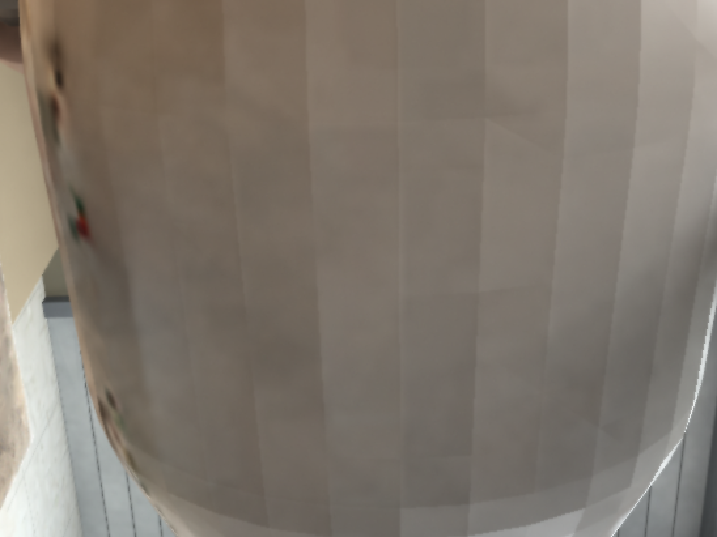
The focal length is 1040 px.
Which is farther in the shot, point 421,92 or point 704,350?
point 704,350

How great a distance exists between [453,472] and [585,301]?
14mm

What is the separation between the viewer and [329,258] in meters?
0.063

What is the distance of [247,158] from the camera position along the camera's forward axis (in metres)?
0.062

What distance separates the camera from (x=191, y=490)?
0.076m

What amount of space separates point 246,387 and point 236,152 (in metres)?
0.016

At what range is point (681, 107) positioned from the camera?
0.215ft

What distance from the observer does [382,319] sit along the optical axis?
6.5cm

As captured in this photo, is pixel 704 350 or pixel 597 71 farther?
pixel 704 350

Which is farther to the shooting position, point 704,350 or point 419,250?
point 704,350

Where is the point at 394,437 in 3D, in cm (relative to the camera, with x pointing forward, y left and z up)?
(6.8, -0.2, -1.1)

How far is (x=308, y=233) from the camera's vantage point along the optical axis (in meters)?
0.063

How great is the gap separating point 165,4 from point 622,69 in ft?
0.088

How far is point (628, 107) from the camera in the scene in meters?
0.063

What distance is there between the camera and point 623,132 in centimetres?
6.3

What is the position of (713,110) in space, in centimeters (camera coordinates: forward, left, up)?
(6.8, -2.3, 1.0)

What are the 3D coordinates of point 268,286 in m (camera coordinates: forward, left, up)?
(0.065, 0.006, -0.001)

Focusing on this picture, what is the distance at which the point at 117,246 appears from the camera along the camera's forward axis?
7.0 centimetres
